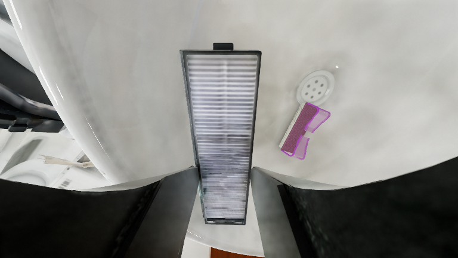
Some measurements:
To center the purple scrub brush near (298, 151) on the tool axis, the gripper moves 9.9 centimetres to the right and 4.5 centimetres down.
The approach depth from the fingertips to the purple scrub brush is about 6.8 centimetres.
